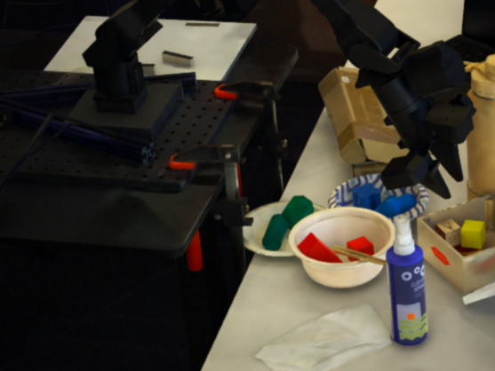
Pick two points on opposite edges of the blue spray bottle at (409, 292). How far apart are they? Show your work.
Actual size ≈ 5.0 cm
Opposite edges: (388, 294), (425, 291)
Size in the image = sqrt((425 - 388)^2 + (294 - 291)^2) = 37 px
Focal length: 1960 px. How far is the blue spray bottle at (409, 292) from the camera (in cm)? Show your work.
Depth = focal length * actual size / size in the image = 1960 * 5.0 / 37 = 264.9 cm
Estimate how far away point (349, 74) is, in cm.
320.4
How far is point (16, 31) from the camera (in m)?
3.299
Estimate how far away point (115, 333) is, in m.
4.080
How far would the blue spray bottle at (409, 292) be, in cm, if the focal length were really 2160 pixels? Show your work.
Depth = focal length * actual size / size in the image = 2160 * 5.0 / 37 = 291.9 cm
